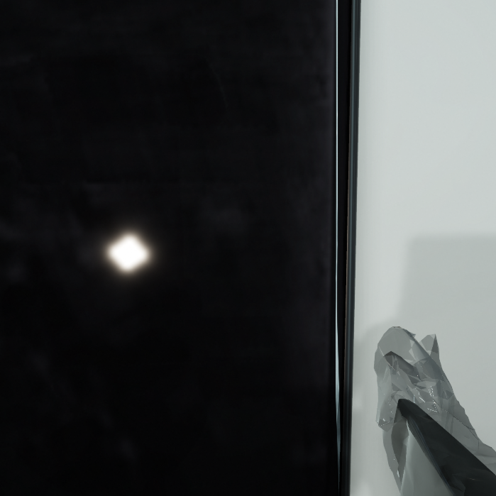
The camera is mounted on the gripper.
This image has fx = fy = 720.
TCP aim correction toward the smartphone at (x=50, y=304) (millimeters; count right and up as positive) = [-4, 17]
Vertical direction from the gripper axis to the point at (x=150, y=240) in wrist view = up
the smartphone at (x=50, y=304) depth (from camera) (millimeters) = 105
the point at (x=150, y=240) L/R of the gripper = right
